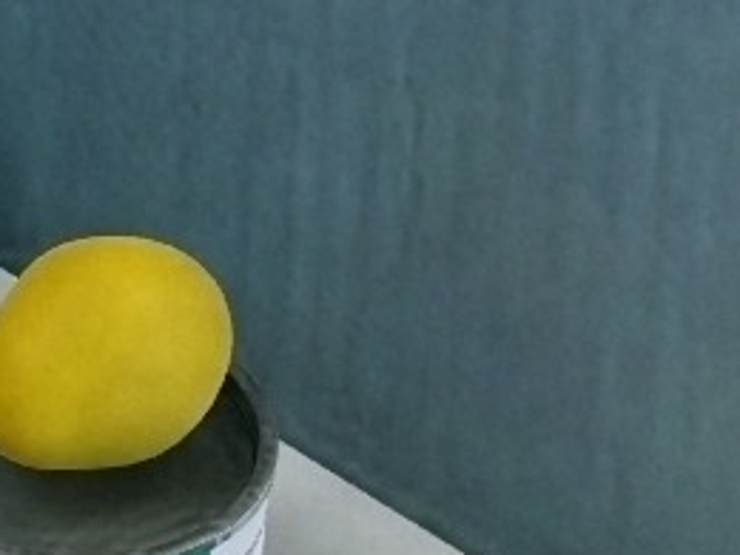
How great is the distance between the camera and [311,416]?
1275mm

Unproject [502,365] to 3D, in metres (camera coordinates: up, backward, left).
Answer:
(-0.015, -1.234, -0.022)

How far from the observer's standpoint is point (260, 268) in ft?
4.153

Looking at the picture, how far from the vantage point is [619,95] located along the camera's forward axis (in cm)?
118.3

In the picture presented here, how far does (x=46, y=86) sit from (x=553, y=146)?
120 mm

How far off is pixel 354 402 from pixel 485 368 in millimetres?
36

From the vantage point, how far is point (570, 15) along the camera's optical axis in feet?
3.879

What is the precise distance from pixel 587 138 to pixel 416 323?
0.214ft

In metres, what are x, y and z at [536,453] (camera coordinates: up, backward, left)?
(-0.030, -1.239, -0.028)

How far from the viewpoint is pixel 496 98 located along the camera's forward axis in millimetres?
1204

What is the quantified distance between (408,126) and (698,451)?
7.3cm

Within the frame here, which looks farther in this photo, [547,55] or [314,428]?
[314,428]

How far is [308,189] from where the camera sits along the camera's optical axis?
1247 millimetres

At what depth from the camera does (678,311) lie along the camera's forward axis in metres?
1.198

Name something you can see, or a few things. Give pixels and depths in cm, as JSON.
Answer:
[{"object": "yellow lemon", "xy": [132, 382], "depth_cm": 116.2}]

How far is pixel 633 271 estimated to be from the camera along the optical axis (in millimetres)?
1201
